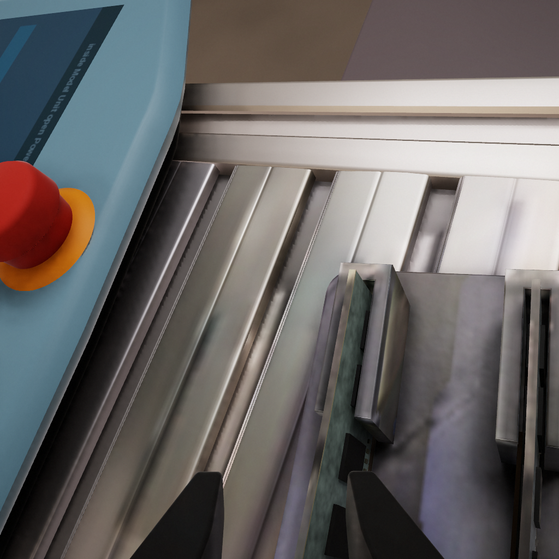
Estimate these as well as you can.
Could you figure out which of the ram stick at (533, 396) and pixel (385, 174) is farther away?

Pixel (385, 174)

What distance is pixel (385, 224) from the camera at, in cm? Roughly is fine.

17 cm

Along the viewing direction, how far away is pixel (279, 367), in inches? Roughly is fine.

6 in

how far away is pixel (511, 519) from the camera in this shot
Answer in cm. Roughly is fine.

12 cm

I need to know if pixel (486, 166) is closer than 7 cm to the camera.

No

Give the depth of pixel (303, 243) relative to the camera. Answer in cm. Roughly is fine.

19 cm

